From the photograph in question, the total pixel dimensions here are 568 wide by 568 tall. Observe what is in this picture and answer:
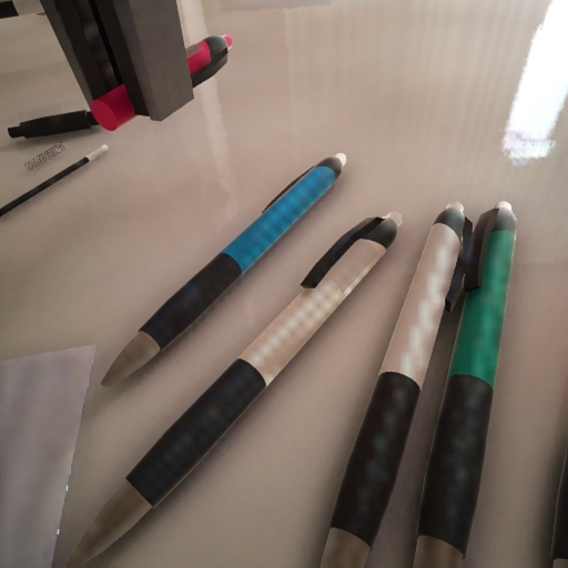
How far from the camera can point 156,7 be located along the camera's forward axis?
128 mm

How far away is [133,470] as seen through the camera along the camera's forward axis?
9.1cm

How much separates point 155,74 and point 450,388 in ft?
0.43

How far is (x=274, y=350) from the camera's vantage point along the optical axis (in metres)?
0.11

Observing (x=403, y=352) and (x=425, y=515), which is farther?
(x=403, y=352)

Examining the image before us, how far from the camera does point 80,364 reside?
12.1cm

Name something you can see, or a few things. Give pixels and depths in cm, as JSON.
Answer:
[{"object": "black ink refill", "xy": [94, 153], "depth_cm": 21.9}, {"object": "green pen", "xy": [497, 224], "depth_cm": 13.8}, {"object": "blue pen", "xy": [180, 315], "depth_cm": 12.3}, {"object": "white pen", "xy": [358, 257], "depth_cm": 13.3}]

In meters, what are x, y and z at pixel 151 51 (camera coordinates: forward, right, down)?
(0.132, -0.042, -0.074)

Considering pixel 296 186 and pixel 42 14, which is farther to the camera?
pixel 42 14

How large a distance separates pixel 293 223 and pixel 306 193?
0.044 feet

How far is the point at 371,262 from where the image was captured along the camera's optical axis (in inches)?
5.35

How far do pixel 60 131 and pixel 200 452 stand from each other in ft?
0.74

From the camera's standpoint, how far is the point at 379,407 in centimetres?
9.5

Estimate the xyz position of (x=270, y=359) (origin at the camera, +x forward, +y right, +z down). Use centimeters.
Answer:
(10.8, -0.4, 2.0)

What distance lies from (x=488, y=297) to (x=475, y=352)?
20mm

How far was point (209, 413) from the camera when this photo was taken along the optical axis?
0.320 ft

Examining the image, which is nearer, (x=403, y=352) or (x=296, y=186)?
(x=403, y=352)

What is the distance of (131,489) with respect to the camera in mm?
88
